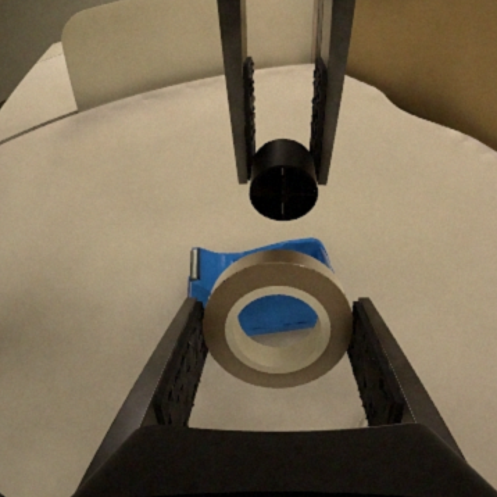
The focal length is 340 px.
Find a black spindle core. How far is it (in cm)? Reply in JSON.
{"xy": [283, 197], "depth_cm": 12.6}
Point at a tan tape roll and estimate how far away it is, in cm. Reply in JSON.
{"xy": [232, 289], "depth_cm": 10.6}
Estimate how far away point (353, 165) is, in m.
0.366
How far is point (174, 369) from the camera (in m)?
0.079
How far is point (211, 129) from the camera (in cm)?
43.4
